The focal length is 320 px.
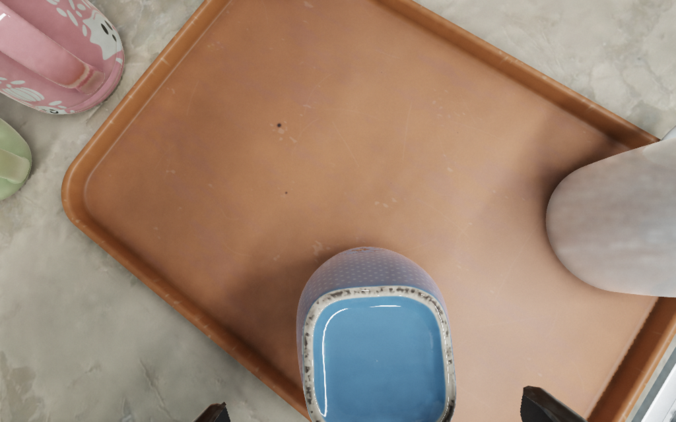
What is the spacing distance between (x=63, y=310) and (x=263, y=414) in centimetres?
15.9

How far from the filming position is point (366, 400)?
0.104 meters

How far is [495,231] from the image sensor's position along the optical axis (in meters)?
0.210

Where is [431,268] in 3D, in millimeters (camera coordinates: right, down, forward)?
(62, 38, 209)

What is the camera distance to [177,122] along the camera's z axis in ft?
0.778

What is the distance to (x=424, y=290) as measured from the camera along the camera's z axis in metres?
0.107

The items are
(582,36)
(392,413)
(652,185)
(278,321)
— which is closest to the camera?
(392,413)

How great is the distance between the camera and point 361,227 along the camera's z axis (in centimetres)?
21.6

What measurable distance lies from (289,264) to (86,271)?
0.148 m

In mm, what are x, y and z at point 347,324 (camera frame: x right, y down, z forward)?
(3, 39, 108)

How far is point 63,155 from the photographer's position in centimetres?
24.3

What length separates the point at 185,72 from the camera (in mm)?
243

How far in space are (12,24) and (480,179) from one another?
0.263 meters

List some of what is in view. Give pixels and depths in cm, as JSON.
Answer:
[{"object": "blue mug", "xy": [401, 353], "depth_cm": 10.6}]

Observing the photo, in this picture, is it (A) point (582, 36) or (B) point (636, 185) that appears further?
(A) point (582, 36)

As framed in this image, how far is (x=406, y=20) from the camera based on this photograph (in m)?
0.237

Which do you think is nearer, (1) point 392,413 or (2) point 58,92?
(1) point 392,413

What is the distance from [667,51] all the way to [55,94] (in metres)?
0.427
